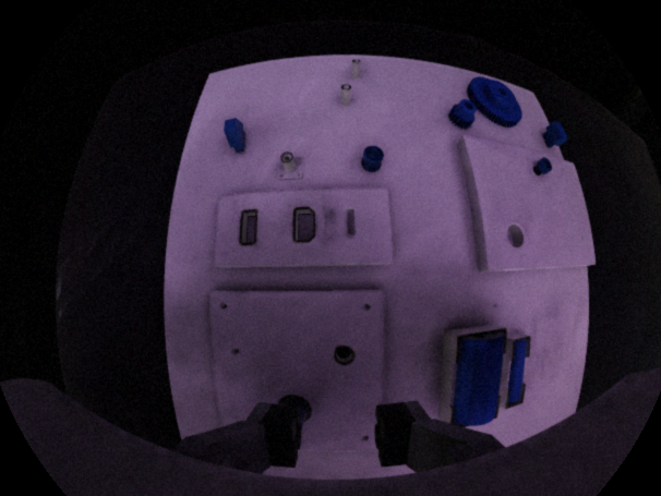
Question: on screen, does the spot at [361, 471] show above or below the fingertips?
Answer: Below

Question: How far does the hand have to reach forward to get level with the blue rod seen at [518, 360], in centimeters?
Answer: About 5.5 centimeters

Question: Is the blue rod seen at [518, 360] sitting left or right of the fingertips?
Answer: Right

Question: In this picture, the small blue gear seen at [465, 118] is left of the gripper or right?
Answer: Right

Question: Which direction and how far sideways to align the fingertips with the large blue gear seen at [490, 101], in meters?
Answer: 0.145 meters to the right

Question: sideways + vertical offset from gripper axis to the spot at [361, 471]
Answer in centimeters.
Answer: 1.9 centimeters to the right and 9.2 centimeters down

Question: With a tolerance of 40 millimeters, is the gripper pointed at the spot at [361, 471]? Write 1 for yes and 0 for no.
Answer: 0

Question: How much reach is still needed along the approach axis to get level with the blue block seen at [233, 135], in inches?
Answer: About 2.1 inches

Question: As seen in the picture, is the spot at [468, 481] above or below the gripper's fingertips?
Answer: Below

